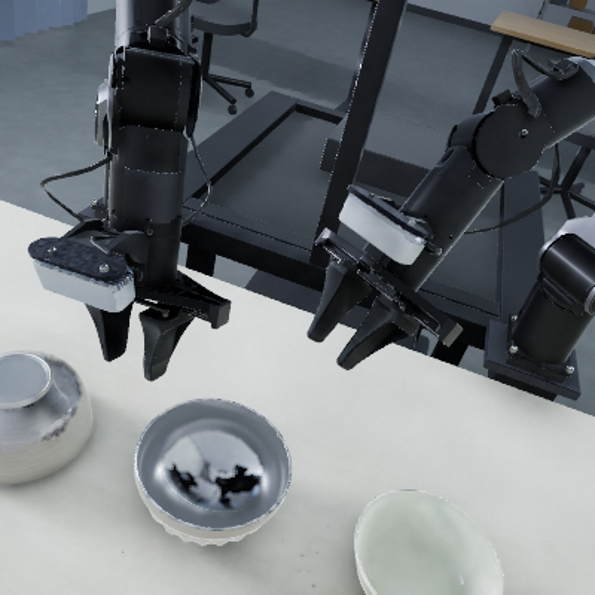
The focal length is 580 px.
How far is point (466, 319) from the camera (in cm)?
83.0
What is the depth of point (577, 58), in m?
0.48
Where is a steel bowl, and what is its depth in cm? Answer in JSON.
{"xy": [226, 484], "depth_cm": 55.3}
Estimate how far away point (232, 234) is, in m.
0.89
